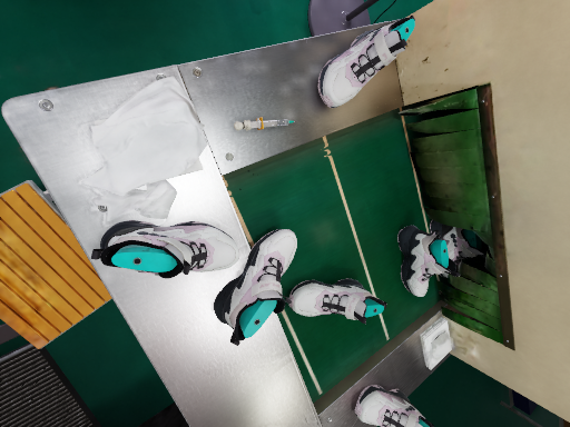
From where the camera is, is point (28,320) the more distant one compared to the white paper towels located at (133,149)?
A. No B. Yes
B
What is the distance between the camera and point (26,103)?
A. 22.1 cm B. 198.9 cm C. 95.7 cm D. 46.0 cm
D
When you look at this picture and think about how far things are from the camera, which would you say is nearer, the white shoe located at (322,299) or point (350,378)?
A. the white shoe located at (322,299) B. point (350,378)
A
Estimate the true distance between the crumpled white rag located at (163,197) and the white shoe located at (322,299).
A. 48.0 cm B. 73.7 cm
A
